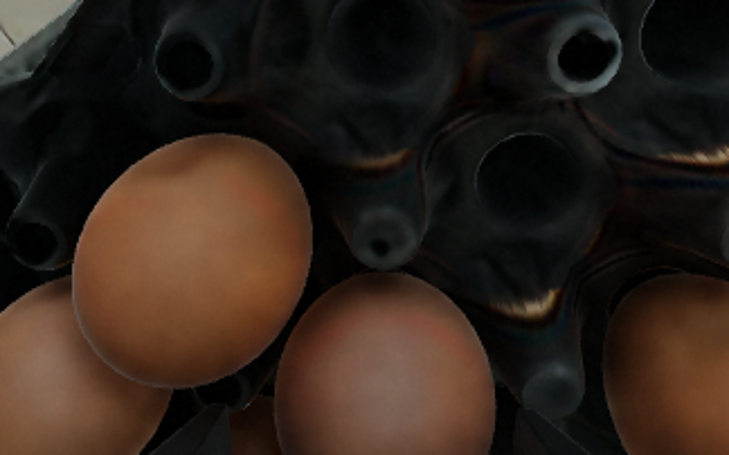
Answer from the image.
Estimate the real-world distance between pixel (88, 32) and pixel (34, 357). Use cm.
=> approximately 6.4 cm
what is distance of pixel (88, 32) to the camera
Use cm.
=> approximately 12.5 cm
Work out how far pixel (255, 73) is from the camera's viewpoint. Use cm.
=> approximately 11.2 cm
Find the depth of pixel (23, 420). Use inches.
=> approximately 4.0 in
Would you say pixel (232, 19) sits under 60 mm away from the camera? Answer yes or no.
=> no
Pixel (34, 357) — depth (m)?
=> approximately 0.106 m
